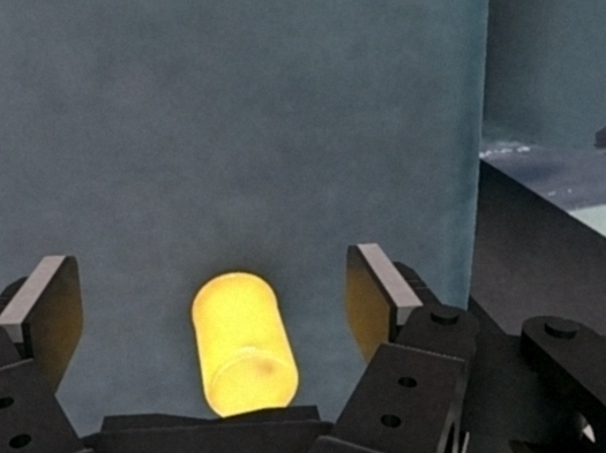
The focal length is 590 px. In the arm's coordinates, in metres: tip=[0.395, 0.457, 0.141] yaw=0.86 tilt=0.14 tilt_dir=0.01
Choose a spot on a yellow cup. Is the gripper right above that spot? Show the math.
Yellow cup: at (238, 369)
Where the gripper would land: (193, 169)
Gap right in the picture ≈ 0.010 m
Gap up in the picture ≈ -0.057 m
Picture right, in the arm's axes = (cos(yaw), sin(yaw)) = (cos(0.86), sin(0.86)) = (0.652, 0.758)
Picture up, in the arm's axes = (-sin(yaw), cos(yaw)) = (-0.758, 0.652)
Move = gap right · picture right + gap up · picture up = 0.010 · (0.652, 0.758) + (-0.057) · (-0.758, 0.652) = (0.050, -0.030) m
Target = tip + move = (0.395, 0.457) + (0.050, -0.030) = (0.445, 0.427) m
Length of the move = √(0.050² + (-0.030)²) = 0.058 m
Lined up (within 0.02 m)? 0.058 ≥ 0.02, so no
